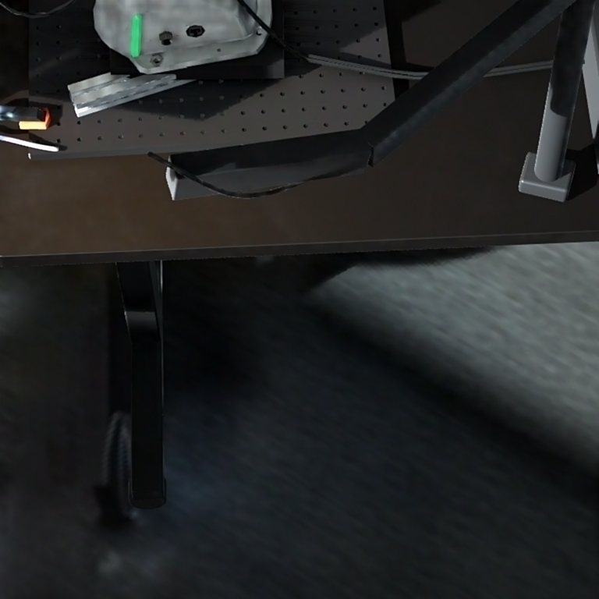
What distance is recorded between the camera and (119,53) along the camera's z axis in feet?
7.449

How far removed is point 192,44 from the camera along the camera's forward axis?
2262 mm

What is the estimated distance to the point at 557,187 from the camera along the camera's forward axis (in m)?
2.201

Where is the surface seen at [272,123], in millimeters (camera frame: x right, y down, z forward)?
(-33, -218, 2265)

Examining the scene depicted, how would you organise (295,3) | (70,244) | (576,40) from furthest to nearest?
(295,3), (70,244), (576,40)

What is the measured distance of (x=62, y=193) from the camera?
2.229 metres

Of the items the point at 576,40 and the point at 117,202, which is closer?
the point at 576,40

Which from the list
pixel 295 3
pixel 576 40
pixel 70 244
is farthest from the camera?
pixel 295 3

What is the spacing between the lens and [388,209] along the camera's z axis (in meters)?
2.216

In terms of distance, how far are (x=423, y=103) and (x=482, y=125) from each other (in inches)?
19.77

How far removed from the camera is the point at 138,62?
7.392ft

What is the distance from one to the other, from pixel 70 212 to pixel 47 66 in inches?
8.46

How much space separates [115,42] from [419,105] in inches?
23.71

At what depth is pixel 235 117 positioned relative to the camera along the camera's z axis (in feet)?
7.446

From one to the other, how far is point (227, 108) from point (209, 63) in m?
0.060

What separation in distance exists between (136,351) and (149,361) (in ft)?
0.094

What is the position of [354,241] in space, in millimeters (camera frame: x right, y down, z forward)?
(66, -70, 2194)

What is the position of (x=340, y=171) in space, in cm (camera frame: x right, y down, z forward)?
(4.0, -12.4, 177.4)

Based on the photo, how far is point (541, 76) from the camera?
2314 mm

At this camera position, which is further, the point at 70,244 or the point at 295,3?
the point at 295,3

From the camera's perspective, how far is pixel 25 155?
2257 mm

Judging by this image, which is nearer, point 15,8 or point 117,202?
point 117,202

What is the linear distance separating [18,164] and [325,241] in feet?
1.291
